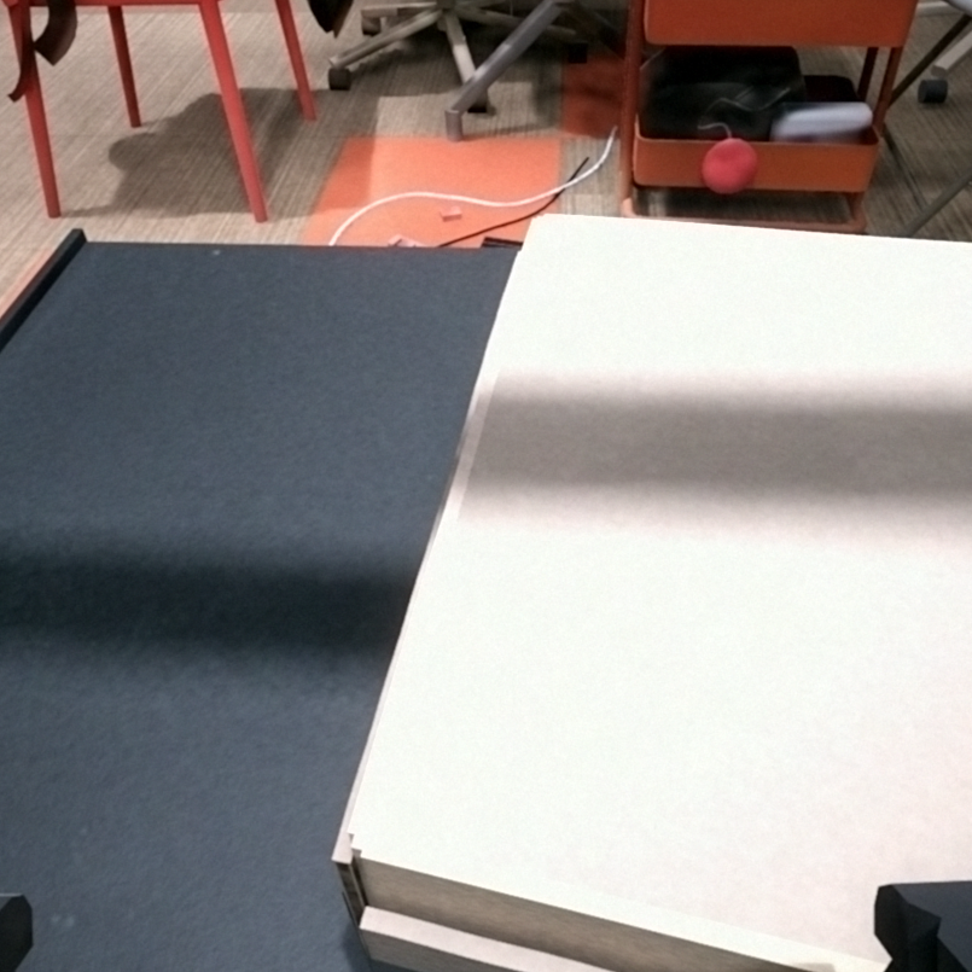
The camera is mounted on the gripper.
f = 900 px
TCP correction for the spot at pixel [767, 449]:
0.066 m to the right; 0.038 m up
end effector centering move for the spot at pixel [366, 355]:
0.039 m to the left; 0.064 m up
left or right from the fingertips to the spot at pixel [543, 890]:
right
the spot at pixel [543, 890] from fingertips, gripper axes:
0.012 m to the right; 0.019 m down; 0.045 m forward
